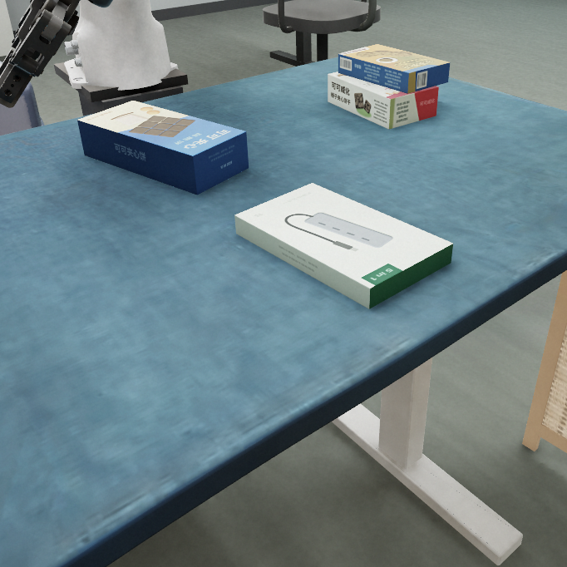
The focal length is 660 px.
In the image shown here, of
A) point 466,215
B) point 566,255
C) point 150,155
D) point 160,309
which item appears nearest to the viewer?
point 160,309

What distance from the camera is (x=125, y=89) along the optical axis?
1.088 metres

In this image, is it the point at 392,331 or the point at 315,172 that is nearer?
the point at 392,331

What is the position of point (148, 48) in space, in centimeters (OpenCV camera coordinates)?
(-22.4, -39.0, 108.7)

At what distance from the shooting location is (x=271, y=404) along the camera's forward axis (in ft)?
1.591

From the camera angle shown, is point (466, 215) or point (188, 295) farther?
point (466, 215)

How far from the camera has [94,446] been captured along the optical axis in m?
0.460

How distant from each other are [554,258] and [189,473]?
0.413 m

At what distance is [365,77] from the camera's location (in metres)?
0.977

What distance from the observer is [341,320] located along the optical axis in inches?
22.22

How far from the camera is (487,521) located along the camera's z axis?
121.6cm

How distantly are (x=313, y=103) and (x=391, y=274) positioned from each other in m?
0.543

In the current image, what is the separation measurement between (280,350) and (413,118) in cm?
54.8

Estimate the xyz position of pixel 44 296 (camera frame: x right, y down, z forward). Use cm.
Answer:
(-21.6, 1.1, 61.2)

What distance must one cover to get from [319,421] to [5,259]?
0.371m

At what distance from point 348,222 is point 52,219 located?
12.92 inches

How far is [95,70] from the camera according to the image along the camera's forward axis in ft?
3.551

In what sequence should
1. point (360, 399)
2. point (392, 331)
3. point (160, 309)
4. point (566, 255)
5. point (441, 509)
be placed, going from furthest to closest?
point (441, 509) > point (566, 255) > point (160, 309) > point (392, 331) > point (360, 399)

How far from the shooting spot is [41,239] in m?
0.699

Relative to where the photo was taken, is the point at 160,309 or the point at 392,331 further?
the point at 160,309

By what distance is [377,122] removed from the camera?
95.0cm

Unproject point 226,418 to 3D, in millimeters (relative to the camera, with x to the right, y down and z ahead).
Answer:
(-40, 96, 475)

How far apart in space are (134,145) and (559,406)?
3.158ft
